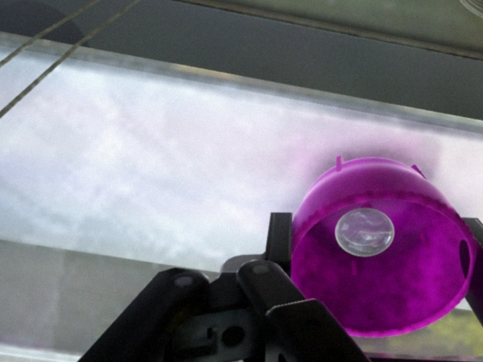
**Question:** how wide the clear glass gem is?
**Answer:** 2.1 centimetres.

